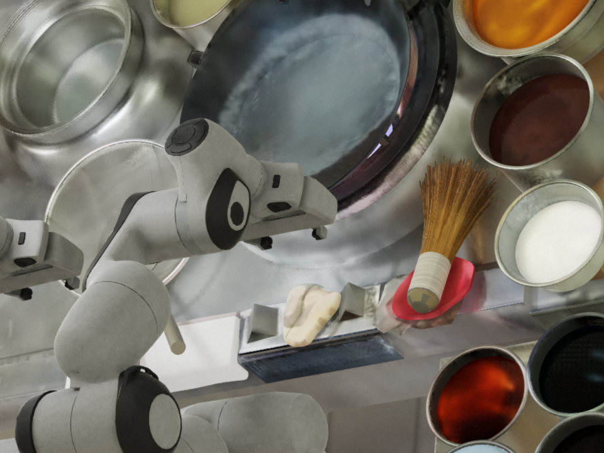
Prompt: What's the z-distance of the cream folded cloth at (302,327) from the camera? Roughly is fine. Say it as you would aloud.
Response: three hundred thirty-four centimetres

Prompt: Report the depth value at the empty steel pot at (39,54). Roughly is fine. Say it as you would aloud.
Response: four hundred centimetres

Prompt: Checking: how far is the cream folded cloth at (302,327) from the empty steel pot at (39,54)? Roughly is fine. Say it as you would aloud.
Response: ninety-four centimetres

Prompt: please estimate depth for the spot at pixel (452,315)
Roughly is fine. Say it as you would aloud.
Response: three hundred twenty centimetres

